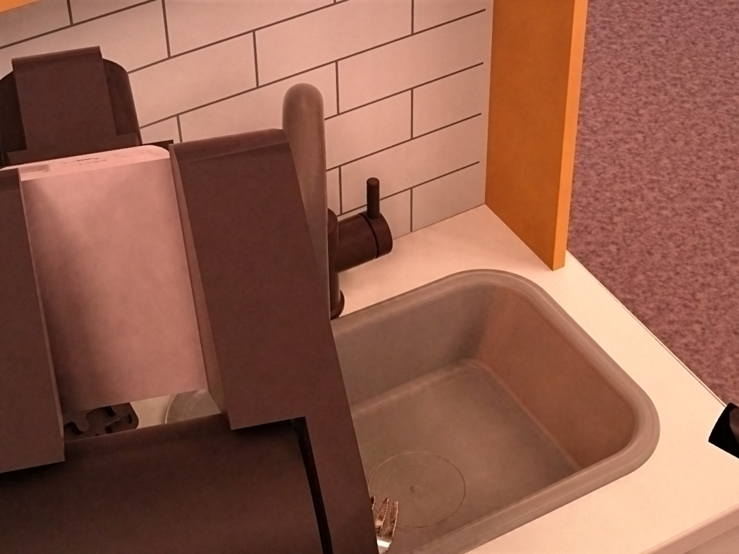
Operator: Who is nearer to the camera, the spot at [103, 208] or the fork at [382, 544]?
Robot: That's the spot at [103, 208].
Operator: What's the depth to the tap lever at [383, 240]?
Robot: Around 98.9 cm.
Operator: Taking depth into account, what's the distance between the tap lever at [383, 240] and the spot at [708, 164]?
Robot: It comes to 122.7 cm.
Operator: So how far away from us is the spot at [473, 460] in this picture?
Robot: Depth: 100.3 cm.
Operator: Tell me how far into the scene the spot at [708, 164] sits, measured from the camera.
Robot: Roughly 213.6 cm from the viewpoint.
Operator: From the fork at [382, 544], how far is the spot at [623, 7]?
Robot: Roughly 165.4 cm in a straight line.
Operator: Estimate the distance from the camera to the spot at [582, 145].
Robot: It's 216.8 cm away.
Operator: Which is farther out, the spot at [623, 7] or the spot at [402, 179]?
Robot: The spot at [623, 7], I'd say.
